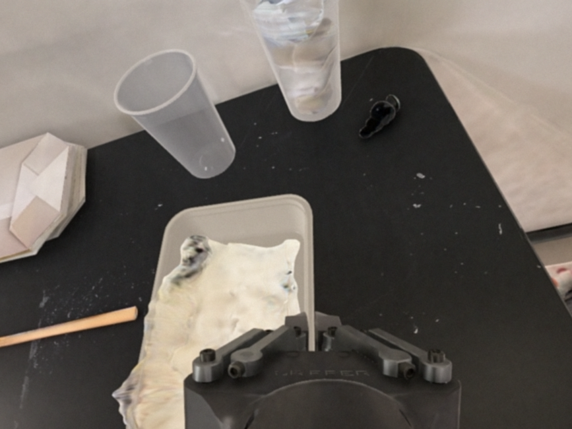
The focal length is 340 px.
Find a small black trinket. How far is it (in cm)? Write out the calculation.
Location: (382, 108)
Edges: (359, 132), (397, 99)
Span in pixels = sqrt((397 - 359)**2 + (132 - 99)**2) = 50 px
Physical span ~ 5.0 cm
Depth = focal length * physical span / span in pixels = 340 * 5.0 / 50 = 34.0 cm
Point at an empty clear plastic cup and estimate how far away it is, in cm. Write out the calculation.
Location: (160, 90)
Edges: (157, 141), (205, 88)
Span in pixels = sqrt((205 - 157)**2 + (141 - 88)**2) = 72 px
Physical span ~ 7.0 cm
Depth = focal length * physical span / span in pixels = 340 * 7.0 / 72 = 33.1 cm
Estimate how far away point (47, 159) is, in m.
0.436
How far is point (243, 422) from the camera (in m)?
0.094
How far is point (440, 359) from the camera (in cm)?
11.3
